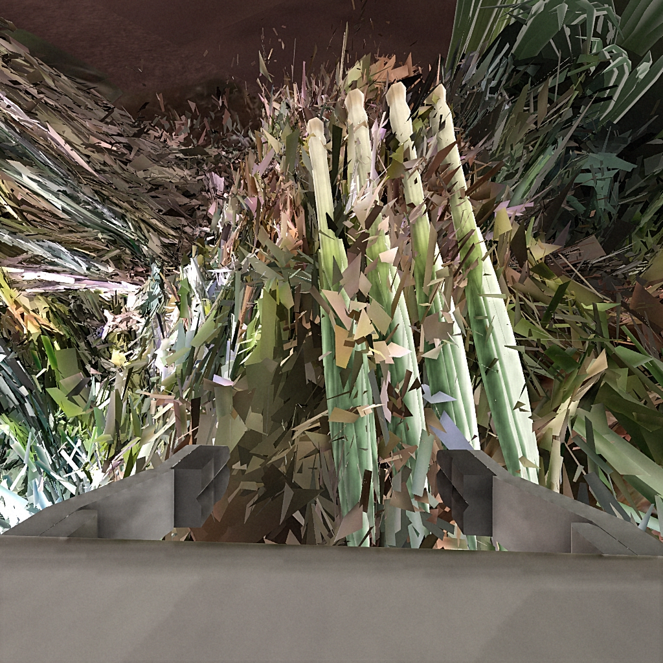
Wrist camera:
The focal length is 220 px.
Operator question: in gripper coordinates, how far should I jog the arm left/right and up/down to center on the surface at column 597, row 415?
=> 23.4 centimeters right and 2.3 centimeters down
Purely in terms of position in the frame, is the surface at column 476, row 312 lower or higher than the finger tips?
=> higher
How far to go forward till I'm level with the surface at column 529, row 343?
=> about 23.9 centimeters
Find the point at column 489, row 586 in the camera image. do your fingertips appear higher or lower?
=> higher
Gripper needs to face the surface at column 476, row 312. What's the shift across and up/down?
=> 15.6 centimeters right and 7.3 centimeters up
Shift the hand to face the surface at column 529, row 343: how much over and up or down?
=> 28.0 centimeters right and 3.5 centimeters up
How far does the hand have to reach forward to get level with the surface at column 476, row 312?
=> about 16.1 centimeters
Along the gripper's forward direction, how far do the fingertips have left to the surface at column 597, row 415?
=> about 11.7 centimeters
